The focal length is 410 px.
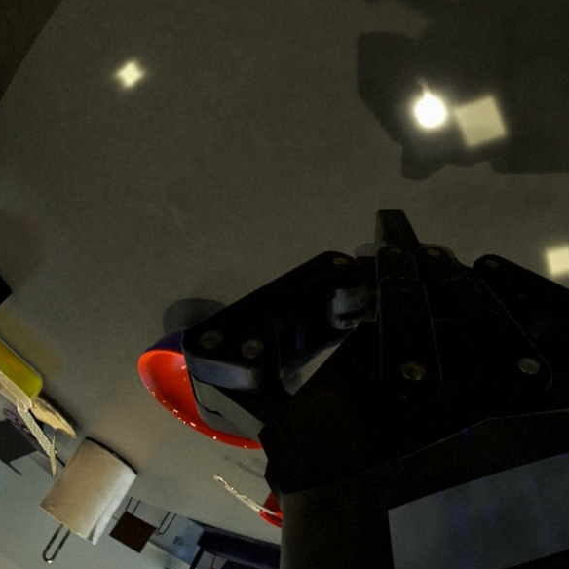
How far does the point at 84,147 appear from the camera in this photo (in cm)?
26.8

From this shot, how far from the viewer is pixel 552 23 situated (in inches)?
4.74

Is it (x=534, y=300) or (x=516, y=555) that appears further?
(x=534, y=300)

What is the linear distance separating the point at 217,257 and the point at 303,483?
0.23 meters

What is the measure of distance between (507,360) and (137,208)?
27.0 cm

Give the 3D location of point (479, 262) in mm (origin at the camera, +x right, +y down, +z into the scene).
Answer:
(60, -7, 117)

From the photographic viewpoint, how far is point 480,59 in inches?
5.70

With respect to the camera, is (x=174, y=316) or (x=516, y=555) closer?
(x=516, y=555)

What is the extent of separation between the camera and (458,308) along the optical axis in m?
0.09

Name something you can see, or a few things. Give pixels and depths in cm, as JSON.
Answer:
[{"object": "white paper towel roll", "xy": [92, 476], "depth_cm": 78.3}, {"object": "yellow plastic container", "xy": [0, 360], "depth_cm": 65.8}]

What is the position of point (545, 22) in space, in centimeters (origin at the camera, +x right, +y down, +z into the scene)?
(10.4, -10.8, 12.2)

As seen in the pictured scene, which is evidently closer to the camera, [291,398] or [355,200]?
[291,398]

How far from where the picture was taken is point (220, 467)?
1.943 feet

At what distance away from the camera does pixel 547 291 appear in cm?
10.2

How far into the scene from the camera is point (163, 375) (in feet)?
1.22

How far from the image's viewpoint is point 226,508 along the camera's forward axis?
2.552 feet

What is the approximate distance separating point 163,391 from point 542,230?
13.35 inches

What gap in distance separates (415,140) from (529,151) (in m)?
0.06
